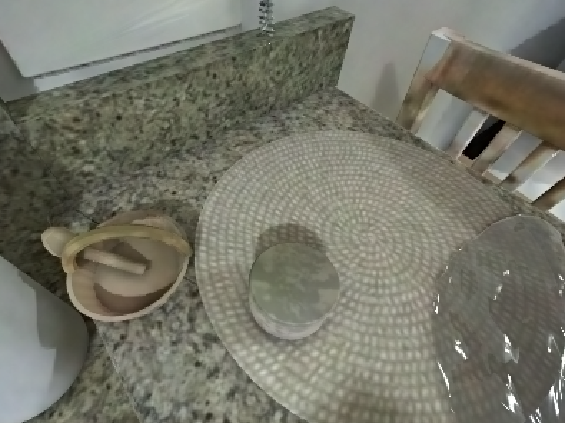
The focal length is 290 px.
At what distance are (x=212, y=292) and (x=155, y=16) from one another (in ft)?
0.94

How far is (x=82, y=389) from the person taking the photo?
290mm

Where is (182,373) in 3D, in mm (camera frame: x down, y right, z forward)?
(132, -84, 216)

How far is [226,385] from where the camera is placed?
21.6 centimetres

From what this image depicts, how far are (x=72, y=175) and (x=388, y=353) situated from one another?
1.176ft

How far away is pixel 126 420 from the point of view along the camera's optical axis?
0.28 metres

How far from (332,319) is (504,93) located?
0.34m

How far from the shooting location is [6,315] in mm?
200

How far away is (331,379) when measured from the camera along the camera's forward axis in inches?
8.95

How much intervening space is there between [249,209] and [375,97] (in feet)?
1.85

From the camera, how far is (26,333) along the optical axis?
0.720ft

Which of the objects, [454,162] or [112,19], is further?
[454,162]

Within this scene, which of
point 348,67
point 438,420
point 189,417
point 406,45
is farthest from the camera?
point 406,45

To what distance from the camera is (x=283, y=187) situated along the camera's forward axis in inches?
13.93

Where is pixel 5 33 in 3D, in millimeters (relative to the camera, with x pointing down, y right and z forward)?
(-145, -232, 224)

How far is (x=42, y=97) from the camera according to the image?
261mm

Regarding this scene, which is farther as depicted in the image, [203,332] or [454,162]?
[454,162]
